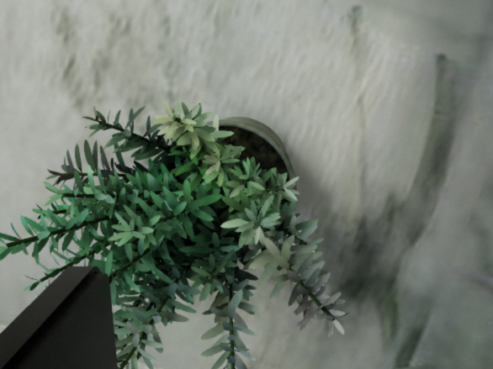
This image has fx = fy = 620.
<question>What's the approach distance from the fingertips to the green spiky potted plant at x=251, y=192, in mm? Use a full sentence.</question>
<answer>For the fingertips to be even with the green spiky potted plant at x=251, y=192, the arm must advance 102 mm.</answer>
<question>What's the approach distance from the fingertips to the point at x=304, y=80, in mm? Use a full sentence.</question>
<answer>For the fingertips to be even with the point at x=304, y=80, the arm must advance 211 mm.</answer>
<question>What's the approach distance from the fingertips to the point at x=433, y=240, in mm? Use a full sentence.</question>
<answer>For the fingertips to be even with the point at x=433, y=240, the arm must advance 212 mm.</answer>
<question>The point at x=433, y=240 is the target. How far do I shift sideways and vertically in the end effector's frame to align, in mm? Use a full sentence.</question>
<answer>The in-plane displacement from the gripper axis to the point at x=433, y=240 amounts to 62 mm right and 66 mm down.</answer>
